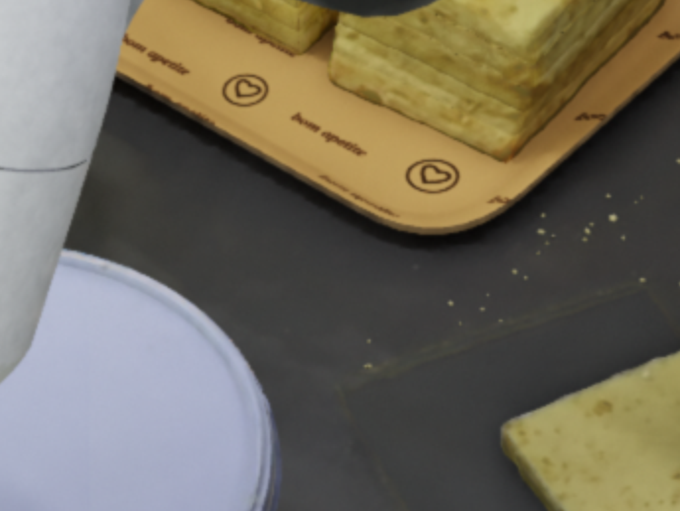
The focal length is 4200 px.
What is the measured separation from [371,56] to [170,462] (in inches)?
14.39

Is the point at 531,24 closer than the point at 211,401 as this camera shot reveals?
No

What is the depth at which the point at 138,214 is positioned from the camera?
200.3 centimetres

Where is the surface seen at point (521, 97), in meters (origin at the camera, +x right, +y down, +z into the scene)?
(0.085, -0.074, 1.980)

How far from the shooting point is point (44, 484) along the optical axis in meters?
1.718

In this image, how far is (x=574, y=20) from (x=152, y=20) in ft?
0.756

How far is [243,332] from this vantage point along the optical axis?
194.5 centimetres

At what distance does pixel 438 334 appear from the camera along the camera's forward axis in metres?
1.938

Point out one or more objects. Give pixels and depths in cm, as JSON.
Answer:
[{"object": "orange tray", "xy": [290, 95], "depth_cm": 204.7}]

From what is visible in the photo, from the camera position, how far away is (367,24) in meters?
2.018

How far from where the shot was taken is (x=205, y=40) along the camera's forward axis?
6.817 ft

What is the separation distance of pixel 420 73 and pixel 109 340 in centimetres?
30.4

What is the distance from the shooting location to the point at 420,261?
6.470ft

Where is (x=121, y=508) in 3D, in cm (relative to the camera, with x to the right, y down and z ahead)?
(-8.9, 10.3, 170.7)

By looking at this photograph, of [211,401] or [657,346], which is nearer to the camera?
[211,401]

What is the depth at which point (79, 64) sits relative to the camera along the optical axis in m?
1.280

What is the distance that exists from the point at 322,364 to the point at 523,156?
0.158m
